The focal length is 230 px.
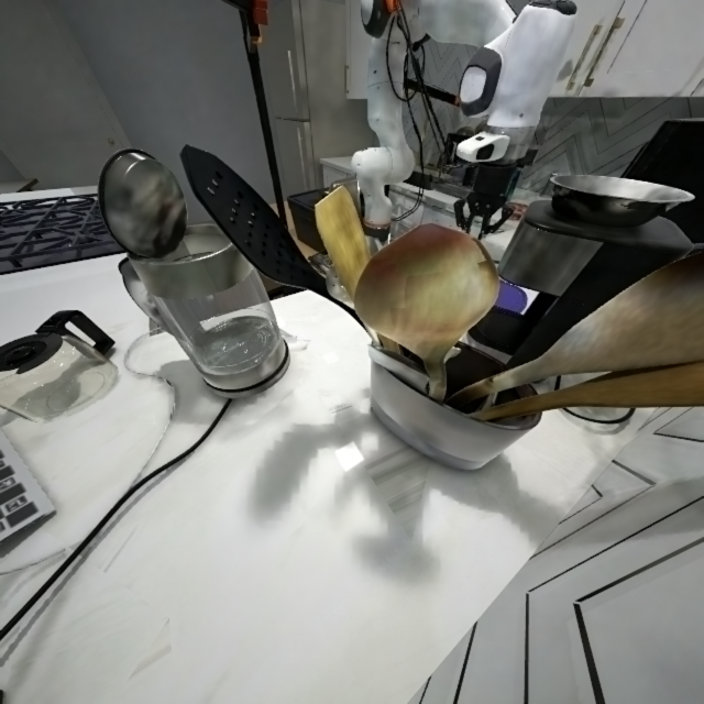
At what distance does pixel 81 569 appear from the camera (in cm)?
24.8

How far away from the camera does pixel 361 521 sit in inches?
10.97

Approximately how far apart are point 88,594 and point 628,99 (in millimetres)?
2129

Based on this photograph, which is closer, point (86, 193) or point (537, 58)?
point (537, 58)

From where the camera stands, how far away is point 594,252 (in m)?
0.267

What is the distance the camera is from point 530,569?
239 mm

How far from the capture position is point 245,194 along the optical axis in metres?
0.179

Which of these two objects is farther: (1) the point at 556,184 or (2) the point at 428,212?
(2) the point at 428,212

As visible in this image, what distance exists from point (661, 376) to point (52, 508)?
61.6cm

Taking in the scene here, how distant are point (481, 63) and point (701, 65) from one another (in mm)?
926

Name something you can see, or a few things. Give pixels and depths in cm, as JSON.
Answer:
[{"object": "glass kettle", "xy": [226, 315], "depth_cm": 28.7}, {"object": "coffee pot", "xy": [59, 359], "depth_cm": 33.8}, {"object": "black slotted utensil", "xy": [277, 266], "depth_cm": 18.6}, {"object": "wooden spoon", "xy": [431, 263], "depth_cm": 11.0}]

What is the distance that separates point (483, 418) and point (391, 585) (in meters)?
0.205

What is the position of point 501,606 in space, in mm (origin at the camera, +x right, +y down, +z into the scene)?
(145, 248, 220)

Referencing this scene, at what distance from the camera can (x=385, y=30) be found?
0.571m

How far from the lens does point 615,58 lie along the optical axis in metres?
0.804

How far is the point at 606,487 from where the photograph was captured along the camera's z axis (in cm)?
27.5

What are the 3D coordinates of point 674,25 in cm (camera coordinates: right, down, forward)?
(98.7, -99.7, 69.2)

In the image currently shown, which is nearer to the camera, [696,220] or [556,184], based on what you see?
[556,184]
